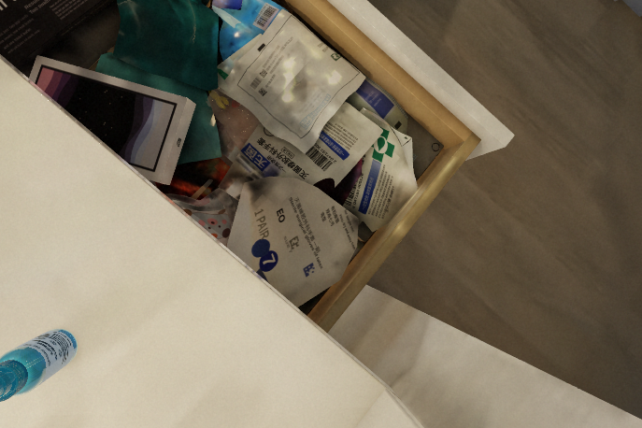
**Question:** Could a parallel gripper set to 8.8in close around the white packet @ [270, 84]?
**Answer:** yes

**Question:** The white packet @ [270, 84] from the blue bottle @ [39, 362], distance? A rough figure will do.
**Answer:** 15in

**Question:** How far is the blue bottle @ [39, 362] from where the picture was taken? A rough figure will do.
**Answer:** 14in

